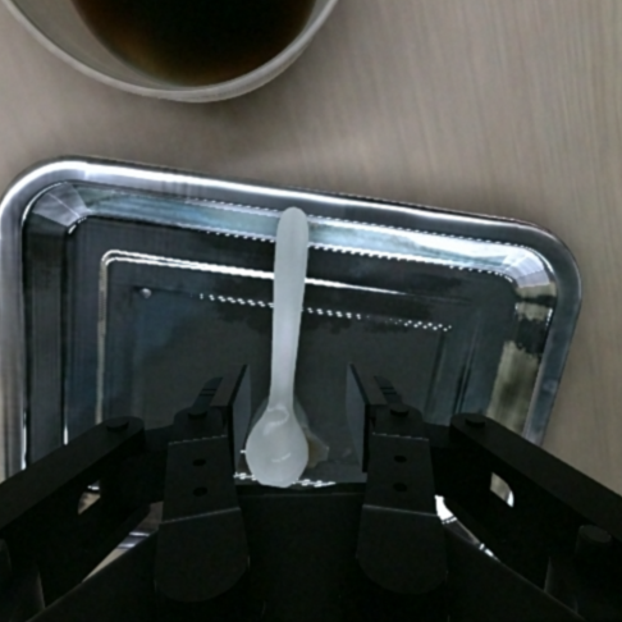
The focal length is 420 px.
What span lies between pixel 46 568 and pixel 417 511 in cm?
7.1

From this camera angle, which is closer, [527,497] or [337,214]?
[527,497]

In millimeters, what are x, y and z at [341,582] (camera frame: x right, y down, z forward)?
(4, 40, 62)

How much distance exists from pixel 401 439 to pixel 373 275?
0.12m

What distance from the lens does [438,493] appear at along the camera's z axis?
4.28 inches

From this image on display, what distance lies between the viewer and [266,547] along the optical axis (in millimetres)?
69

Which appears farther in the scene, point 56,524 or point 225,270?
point 225,270

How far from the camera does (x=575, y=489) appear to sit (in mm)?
82

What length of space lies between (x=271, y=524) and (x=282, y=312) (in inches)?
4.97

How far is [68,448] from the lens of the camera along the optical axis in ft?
0.31

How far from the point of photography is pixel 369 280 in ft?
0.67

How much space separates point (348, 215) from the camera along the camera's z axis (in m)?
0.18

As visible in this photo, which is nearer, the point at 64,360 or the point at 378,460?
the point at 378,460

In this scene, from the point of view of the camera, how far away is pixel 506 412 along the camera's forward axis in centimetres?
21.4

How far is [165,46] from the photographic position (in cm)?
16.2

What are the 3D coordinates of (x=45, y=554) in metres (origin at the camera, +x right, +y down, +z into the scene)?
(-0.050, 0.046, 0.080)

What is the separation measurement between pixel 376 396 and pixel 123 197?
0.450ft

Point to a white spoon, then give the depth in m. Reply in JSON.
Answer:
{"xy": [273, 456], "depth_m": 0.205}
